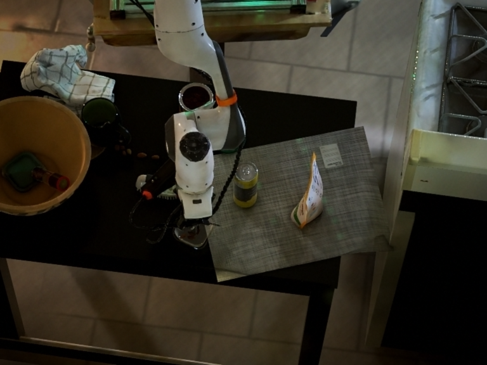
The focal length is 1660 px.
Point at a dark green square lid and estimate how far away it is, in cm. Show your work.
Pixel: (13, 174)
Edges: (10, 184), (38, 159)
Apparent span = sqrt((38 - 10)^2 + (184 - 159)^2) = 38 px
Physical span ≈ 9.4 cm
Depth = focal length * physical span / apparent span = 1660 * 9.4 / 38 = 410.6 cm
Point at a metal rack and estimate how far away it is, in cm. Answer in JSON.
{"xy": [466, 95], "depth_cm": 397.0}
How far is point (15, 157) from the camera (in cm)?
407.1
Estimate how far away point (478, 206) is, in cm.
379.5
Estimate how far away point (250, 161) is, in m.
4.104
